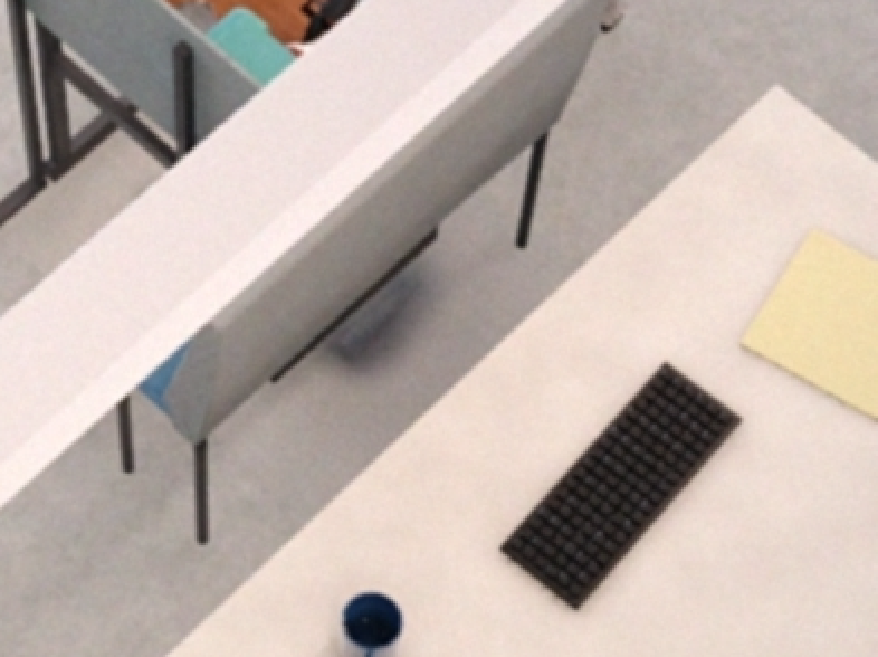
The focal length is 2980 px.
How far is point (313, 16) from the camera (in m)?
4.273
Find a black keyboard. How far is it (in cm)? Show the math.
Position in the image: (644, 483)
Endpoints: (583, 451), (658, 517)
Apparent size = sqrt((658 - 583)^2 + (517 - 451)^2) = 100 px
True size ≈ 13.2 cm
Depth = focal length * true size / apparent size = 2980 * 13.2 / 100 = 393.4 cm
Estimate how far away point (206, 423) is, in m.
4.275
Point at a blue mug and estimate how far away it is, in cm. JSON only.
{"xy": [369, 640], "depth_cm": 389.4}
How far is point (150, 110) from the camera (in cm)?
444.3
